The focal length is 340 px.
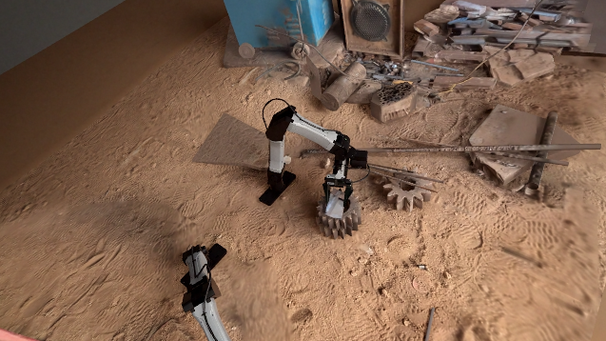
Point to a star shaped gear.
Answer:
(399,198)

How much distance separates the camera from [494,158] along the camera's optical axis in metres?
1.361

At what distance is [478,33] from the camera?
5.893 feet

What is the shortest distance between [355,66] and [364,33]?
256mm

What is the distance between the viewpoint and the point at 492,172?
52.84 inches

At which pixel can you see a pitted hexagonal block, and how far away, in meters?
(396, 101), 1.612 meters

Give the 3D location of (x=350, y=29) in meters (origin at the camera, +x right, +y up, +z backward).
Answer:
(0.262, 0.782, -1.893)

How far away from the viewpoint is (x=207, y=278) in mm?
1048

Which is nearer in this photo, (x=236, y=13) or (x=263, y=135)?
(x=263, y=135)

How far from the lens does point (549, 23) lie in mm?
1745

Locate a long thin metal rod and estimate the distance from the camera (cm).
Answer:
(392, 150), 150.7 cm

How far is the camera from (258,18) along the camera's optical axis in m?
1.905

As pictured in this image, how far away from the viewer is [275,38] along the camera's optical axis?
1.954 m

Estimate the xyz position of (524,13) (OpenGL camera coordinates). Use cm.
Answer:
(113.6, 80.3, -175.3)

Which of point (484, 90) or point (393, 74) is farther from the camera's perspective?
point (393, 74)

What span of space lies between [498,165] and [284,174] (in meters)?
0.896

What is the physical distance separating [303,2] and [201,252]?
1.327 meters

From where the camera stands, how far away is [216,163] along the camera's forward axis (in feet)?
5.741

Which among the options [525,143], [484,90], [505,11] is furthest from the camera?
[505,11]

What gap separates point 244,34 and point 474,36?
1.272 metres
